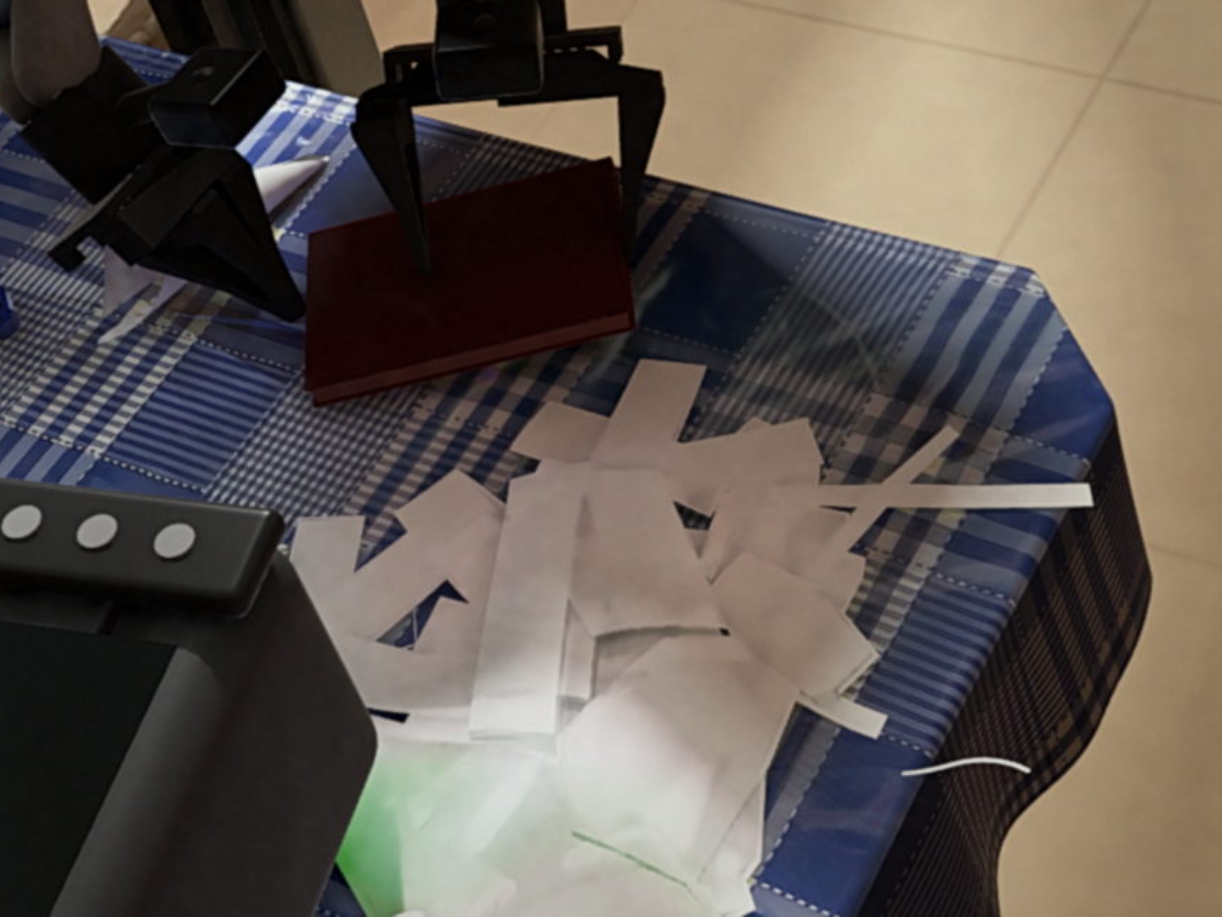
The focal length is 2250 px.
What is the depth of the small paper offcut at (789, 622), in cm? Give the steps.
Actual size ≈ 7.0 cm
Edge pixels: (722, 572), (859, 675)
Size in the image = √((859 - 722)² + (675 - 572)²) = 171 px
Depth = focal length × actual size / size in the image = 2250 × 7.0 / 171 = 92.1 cm
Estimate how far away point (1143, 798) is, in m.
1.637
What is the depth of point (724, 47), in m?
2.259
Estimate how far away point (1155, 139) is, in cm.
206.3
